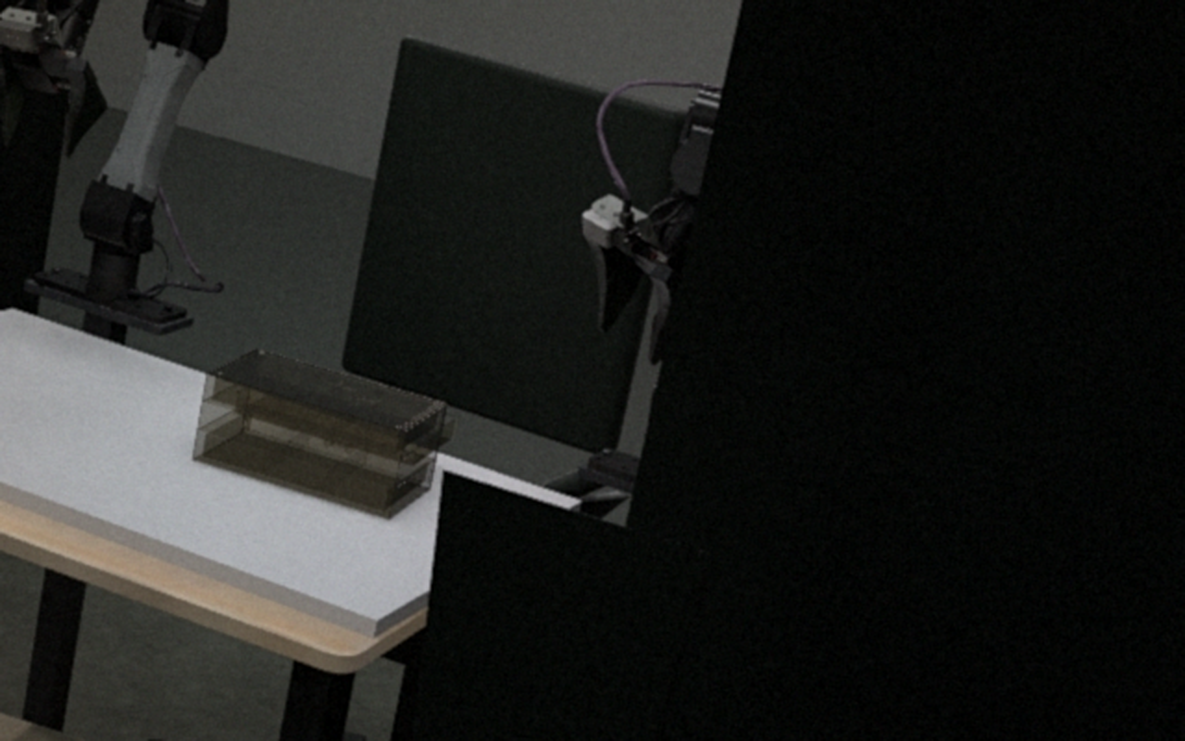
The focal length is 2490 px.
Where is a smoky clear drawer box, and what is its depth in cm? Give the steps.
Position in the image: (347, 441)
Endpoints: (202, 399), (435, 467)
Apparent span = √((435 − 202)² + (467 − 399)²) = 243 px
True span ≈ 26.9 cm
Depth = focal length × true span ÷ apparent span = 2490 × 26.9 ÷ 243 = 275.6 cm
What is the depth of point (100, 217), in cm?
315.7
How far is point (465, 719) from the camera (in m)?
1.851
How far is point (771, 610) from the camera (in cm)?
174.5
